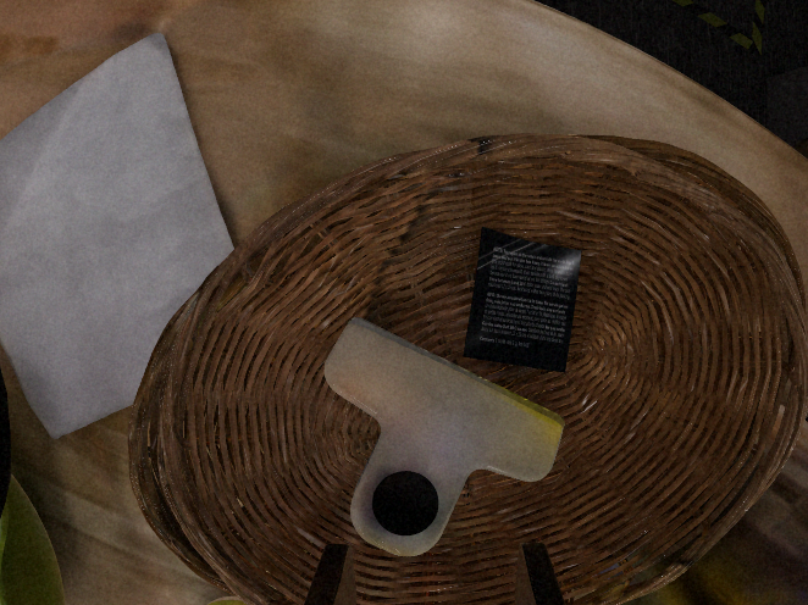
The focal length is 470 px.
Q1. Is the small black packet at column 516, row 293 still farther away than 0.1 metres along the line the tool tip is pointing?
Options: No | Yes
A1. No

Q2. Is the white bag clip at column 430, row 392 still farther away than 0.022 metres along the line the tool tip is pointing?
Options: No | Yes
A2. Yes

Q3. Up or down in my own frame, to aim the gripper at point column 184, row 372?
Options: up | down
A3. up

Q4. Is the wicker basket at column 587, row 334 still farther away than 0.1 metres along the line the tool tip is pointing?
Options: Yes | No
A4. No

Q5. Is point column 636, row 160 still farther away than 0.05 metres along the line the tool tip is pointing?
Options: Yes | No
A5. No

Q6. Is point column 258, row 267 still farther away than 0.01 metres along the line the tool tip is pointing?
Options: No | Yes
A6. Yes

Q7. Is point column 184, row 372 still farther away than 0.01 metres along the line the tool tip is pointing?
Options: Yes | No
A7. Yes

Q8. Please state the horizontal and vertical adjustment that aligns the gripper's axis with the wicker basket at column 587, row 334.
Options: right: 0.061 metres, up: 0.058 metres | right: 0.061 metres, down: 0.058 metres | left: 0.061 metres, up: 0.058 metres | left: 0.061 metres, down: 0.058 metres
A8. right: 0.061 metres, up: 0.058 metres

